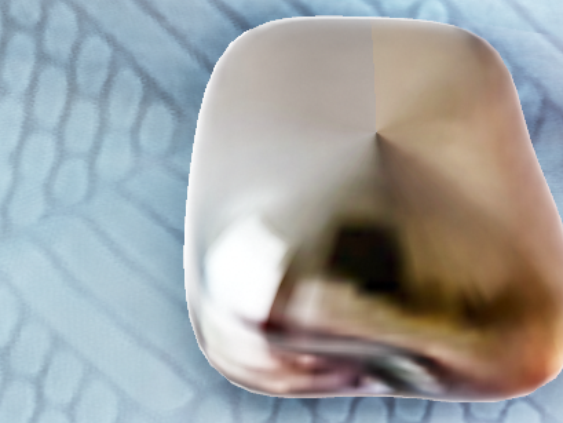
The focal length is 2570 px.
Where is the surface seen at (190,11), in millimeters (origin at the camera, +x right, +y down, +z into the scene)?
(-21, -47, 602)

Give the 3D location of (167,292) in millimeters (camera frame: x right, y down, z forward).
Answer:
(-25, 18, 571)

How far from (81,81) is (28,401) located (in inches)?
3.55

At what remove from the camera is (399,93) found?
555 mm

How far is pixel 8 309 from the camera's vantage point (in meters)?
0.565

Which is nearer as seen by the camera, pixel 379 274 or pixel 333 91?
pixel 379 274

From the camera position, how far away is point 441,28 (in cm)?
57.3

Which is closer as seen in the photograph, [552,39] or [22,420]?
[22,420]

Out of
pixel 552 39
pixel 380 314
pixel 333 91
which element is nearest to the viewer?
pixel 380 314

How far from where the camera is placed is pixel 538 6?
1.925 feet

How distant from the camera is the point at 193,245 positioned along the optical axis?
53.6 cm

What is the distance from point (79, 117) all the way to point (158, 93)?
0.020 metres

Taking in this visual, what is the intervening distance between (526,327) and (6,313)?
4.57 inches

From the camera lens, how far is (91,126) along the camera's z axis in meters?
0.599

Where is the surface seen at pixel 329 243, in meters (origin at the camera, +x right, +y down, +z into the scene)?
(0.010, 0.006, 0.522)

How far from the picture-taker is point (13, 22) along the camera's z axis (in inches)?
23.86

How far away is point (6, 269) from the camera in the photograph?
1.875 ft

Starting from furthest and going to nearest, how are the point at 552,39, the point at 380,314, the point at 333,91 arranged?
the point at 552,39, the point at 333,91, the point at 380,314

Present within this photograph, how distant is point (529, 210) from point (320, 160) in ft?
0.154

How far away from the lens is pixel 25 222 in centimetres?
58.0

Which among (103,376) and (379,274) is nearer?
(379,274)

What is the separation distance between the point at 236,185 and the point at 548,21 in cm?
9.6

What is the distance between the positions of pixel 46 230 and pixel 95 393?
4.5 centimetres
